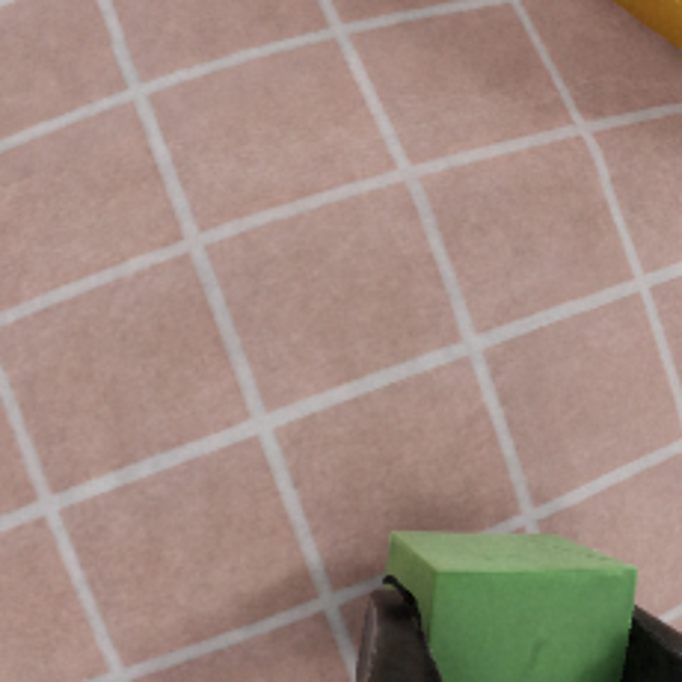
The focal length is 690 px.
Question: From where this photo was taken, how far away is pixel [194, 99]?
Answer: 14.2 cm

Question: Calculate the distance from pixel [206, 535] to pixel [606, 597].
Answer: 7.8 cm

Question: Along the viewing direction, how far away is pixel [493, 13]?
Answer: 15.7 cm

